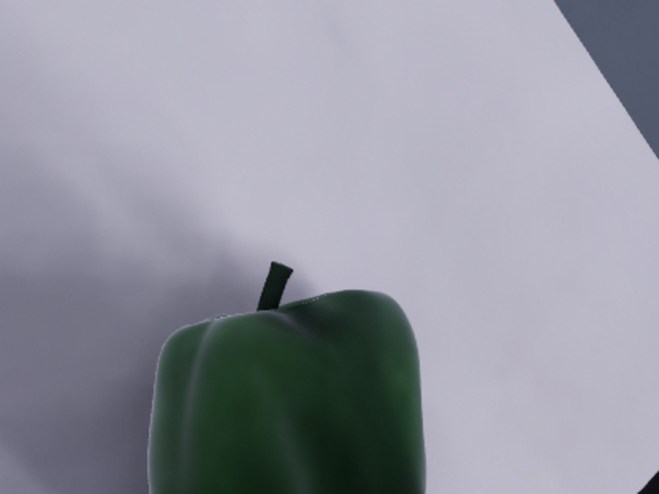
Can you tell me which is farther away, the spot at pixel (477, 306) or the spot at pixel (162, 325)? the spot at pixel (477, 306)
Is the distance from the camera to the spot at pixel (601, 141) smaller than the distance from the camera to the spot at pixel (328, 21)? nope
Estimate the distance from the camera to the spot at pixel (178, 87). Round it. approx. 0.19 metres
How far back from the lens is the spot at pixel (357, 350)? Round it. approx. 0.13 metres
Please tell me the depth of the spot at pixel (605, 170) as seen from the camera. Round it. approx. 0.29 metres
